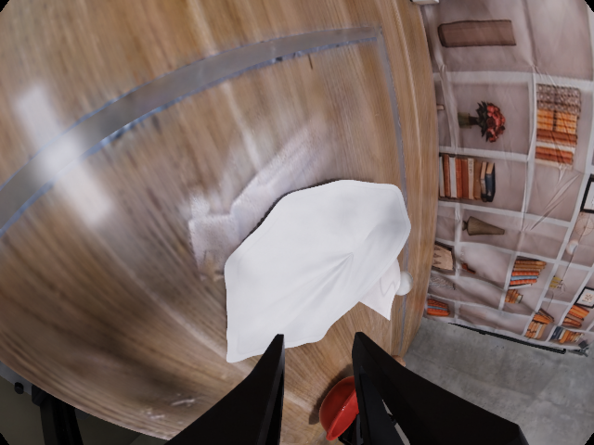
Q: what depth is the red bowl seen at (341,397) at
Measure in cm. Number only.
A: 34.9
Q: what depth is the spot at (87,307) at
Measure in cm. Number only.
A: 9.9
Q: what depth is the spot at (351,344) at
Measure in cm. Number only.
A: 39.3
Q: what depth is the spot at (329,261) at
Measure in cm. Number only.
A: 23.8
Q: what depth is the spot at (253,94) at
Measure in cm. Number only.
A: 15.0
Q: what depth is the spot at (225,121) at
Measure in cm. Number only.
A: 14.2
